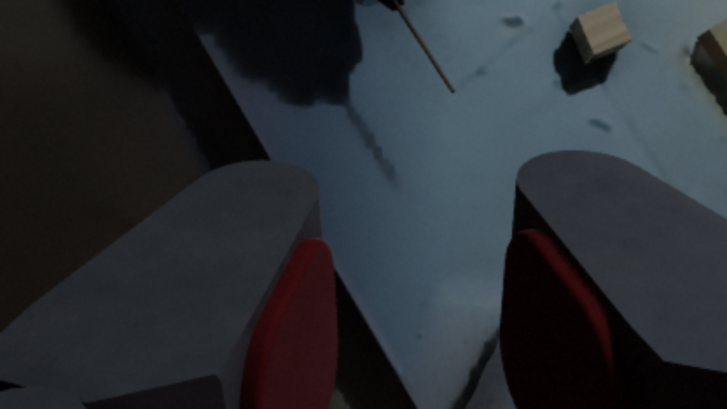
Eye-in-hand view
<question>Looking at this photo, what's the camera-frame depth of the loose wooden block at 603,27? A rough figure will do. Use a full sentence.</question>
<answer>From the viewpoint of this photo, the loose wooden block at 603,27 is 0.18 m away.</answer>
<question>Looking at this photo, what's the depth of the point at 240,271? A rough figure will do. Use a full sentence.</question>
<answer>From the viewpoint of this photo, the point at 240,271 is 0.09 m away.</answer>
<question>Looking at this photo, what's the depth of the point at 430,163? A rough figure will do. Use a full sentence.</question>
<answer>From the viewpoint of this photo, the point at 430,163 is 0.19 m away.</answer>
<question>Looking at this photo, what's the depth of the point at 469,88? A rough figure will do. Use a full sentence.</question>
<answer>From the viewpoint of this photo, the point at 469,88 is 0.19 m away.</answer>
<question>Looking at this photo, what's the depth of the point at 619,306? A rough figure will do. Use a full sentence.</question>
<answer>From the viewpoint of this photo, the point at 619,306 is 0.09 m away.</answer>
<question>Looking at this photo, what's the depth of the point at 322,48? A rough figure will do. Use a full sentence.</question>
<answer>From the viewpoint of this photo, the point at 322,48 is 0.20 m away.</answer>
